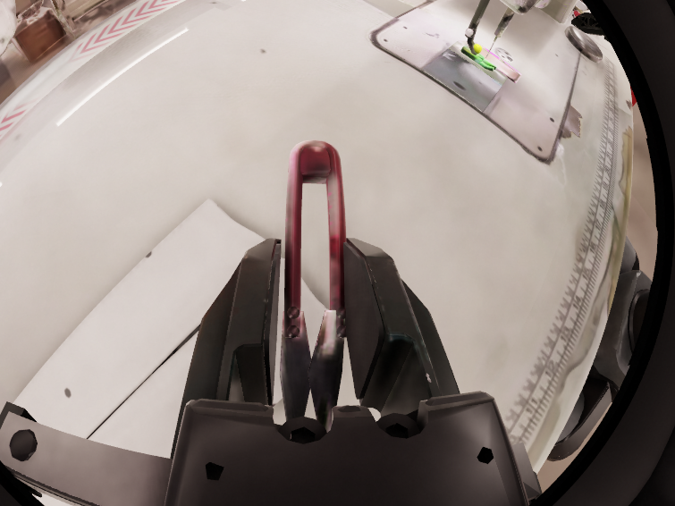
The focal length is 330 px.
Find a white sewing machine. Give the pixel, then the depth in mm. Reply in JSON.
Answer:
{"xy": [471, 15], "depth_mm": 280}

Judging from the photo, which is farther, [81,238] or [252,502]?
[81,238]

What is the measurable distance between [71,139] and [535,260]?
328 mm

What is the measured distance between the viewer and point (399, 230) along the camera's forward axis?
178mm

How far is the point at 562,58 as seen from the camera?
288 mm

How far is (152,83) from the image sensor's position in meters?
0.19

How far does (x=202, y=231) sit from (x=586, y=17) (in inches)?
19.26

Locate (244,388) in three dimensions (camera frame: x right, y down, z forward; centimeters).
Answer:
(-1.9, 2.9, 6.3)

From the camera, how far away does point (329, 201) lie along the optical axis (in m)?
0.11

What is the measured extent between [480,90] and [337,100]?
0.408 feet

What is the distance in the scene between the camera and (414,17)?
0.26m

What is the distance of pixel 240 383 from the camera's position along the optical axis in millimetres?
60

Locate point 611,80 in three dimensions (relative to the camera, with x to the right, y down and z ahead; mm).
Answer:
(399, -236, 308)

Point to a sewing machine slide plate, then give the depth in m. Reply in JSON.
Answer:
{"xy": [462, 76], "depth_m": 0.232}

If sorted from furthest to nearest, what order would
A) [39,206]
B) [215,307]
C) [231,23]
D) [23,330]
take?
[231,23] → [39,206] → [23,330] → [215,307]

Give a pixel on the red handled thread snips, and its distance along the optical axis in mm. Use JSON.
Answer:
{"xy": [325, 361], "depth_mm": 93}

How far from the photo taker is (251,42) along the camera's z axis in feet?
0.71

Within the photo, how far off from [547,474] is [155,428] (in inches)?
53.66

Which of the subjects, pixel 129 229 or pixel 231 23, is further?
pixel 231 23

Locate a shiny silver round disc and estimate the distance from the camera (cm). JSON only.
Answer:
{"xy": [578, 37], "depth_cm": 30.1}

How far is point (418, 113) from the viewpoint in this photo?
210 millimetres
